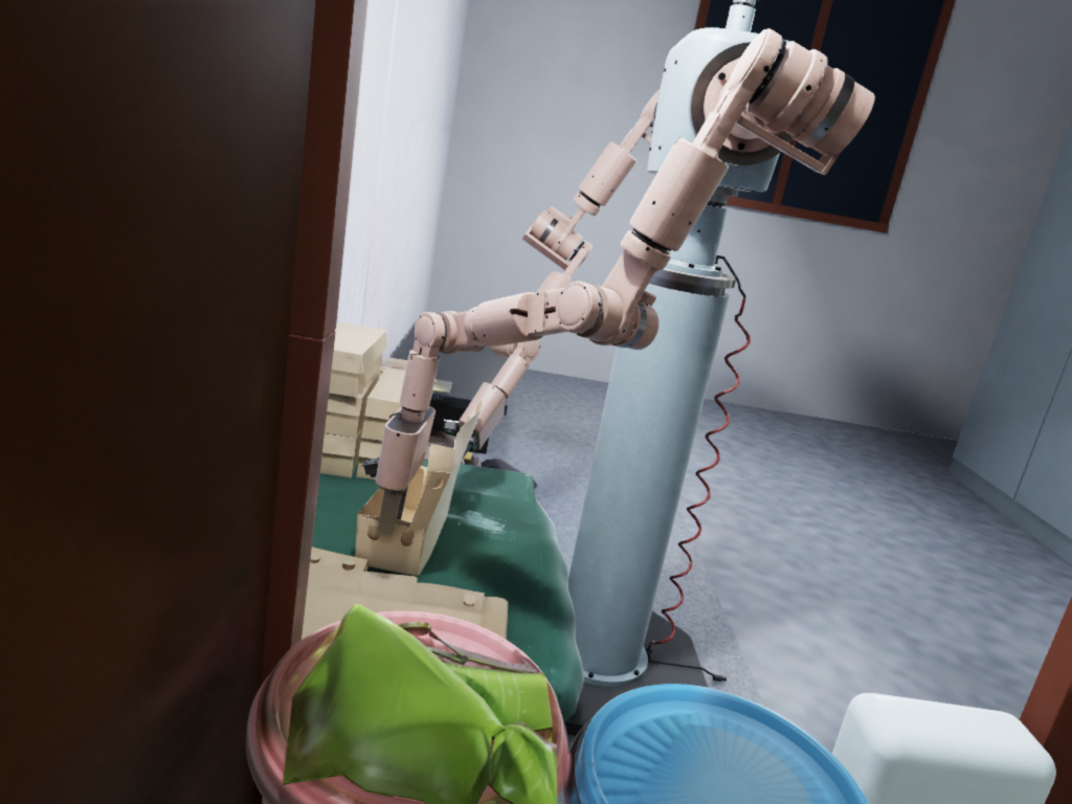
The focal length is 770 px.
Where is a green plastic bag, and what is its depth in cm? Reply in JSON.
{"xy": [373, 666], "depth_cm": 71.3}
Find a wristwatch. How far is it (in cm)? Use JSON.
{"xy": [410, 627], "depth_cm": 80.3}
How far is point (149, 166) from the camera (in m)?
0.459
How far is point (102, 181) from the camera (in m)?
0.424
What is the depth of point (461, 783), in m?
0.627
